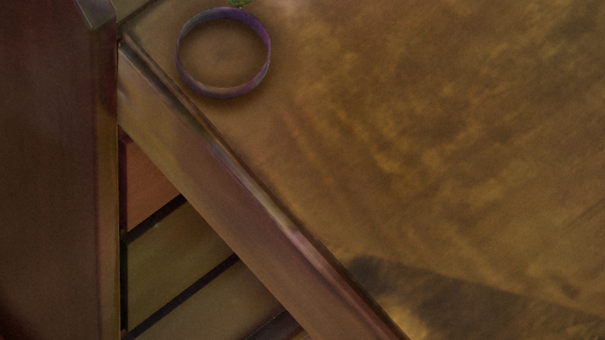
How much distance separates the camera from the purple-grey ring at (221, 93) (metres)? 1.65 m
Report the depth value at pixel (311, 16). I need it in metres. 1.69 m
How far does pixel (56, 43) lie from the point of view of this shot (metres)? 1.72 m
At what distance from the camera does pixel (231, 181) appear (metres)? 1.68 m
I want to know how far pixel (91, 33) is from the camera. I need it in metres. 1.66 m
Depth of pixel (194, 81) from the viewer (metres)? 1.65 m
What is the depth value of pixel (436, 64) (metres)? 1.68 m
